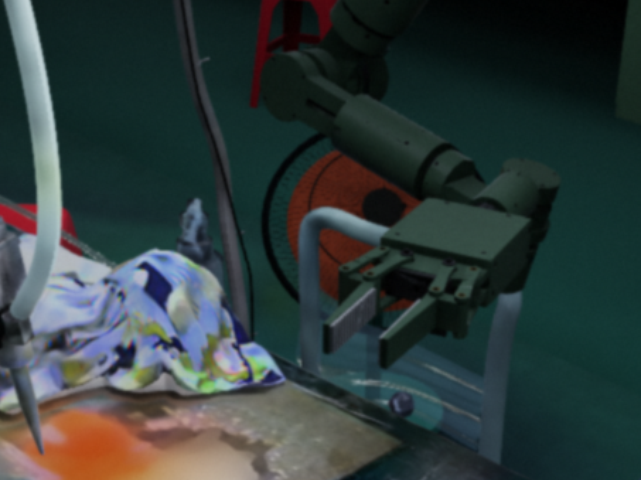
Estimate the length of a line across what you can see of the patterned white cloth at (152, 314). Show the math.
Actual size: about 13.1 cm
Edge pixels: (148, 250), (157, 390)
Apparent size = sqrt((157 - 148)^2 + (390 - 250)^2) = 140 px
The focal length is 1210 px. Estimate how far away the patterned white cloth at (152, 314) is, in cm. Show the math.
Depth = focal length * actual size / apparent size = 1210 * 13.1 / 140 = 113.2 cm
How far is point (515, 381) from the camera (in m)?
2.555
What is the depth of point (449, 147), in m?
1.171
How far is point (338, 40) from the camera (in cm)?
124.5
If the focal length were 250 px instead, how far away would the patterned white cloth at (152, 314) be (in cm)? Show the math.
Depth = focal length * actual size / apparent size = 250 * 13.1 / 140 = 23.4 cm
